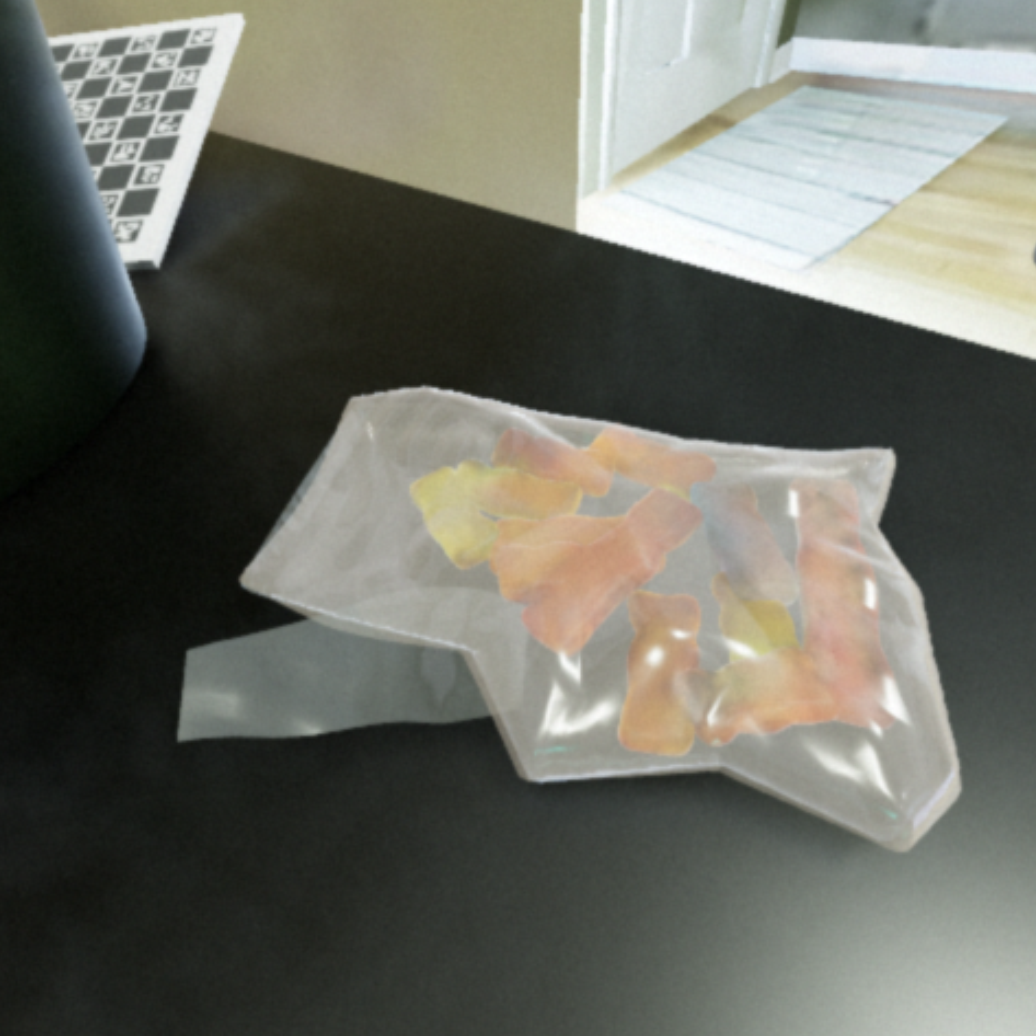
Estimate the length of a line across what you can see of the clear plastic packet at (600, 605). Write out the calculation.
Actual span ~ 13.7 cm
Edge pixels: (256, 553), (932, 656)
Apparent span = sqrt((932 - 256)**2 + (656 - 553)**2) = 684 px
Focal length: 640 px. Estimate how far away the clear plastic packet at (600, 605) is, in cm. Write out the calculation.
Depth = focal length * actual span / apparent span = 640 * 13.7 / 684 = 12.8 cm
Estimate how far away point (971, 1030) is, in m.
0.091
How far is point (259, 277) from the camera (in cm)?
28.6
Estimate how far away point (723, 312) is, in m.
0.220
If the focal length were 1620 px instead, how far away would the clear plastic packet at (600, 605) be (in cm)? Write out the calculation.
Depth = focal length * actual span / apparent span = 1620 * 13.7 / 684 = 32.4 cm
